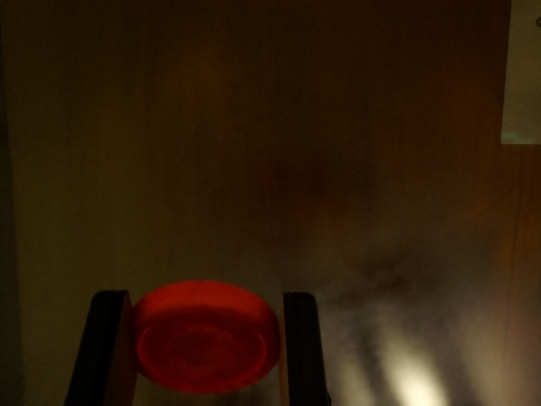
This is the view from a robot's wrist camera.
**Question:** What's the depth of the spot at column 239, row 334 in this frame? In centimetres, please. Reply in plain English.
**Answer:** 11.1 centimeters.

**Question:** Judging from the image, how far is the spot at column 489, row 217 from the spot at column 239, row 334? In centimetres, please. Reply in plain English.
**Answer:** I get 23.0 centimeters.

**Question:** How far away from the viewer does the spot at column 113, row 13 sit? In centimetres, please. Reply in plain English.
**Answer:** Approximately 30.3 centimeters.

